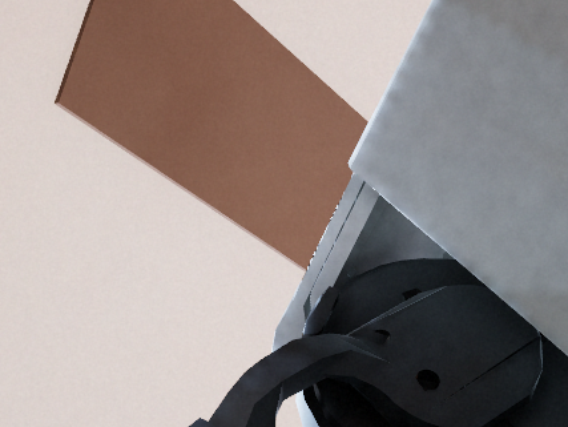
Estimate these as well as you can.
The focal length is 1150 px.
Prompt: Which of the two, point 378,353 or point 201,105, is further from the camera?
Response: Point 201,105

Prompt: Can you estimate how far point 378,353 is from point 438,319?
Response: 0.016 m

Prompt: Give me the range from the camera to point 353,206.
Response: 0.261 m

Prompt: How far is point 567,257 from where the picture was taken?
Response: 0.214 m

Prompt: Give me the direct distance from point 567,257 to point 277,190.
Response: 0.716 m

